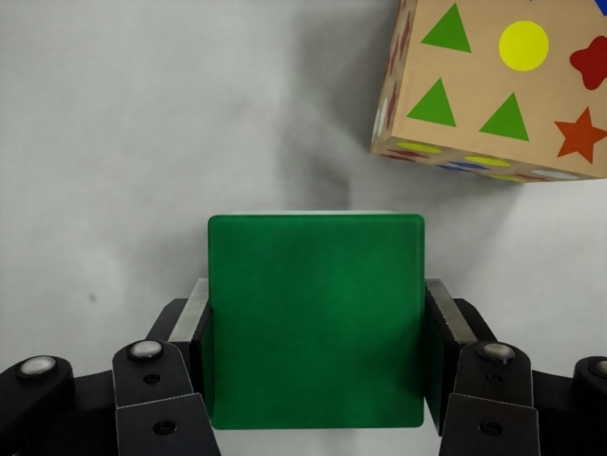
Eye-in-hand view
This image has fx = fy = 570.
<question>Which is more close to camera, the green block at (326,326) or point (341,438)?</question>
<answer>the green block at (326,326)</answer>
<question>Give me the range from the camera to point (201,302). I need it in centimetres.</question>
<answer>approx. 13.3 cm</answer>
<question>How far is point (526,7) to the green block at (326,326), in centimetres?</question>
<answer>approx. 8.9 cm</answer>
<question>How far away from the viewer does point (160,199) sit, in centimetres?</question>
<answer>approx. 19.3 cm</answer>
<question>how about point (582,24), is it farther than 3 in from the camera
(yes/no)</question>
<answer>yes</answer>
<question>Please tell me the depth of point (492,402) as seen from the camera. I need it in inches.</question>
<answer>approx. 3.2 in</answer>
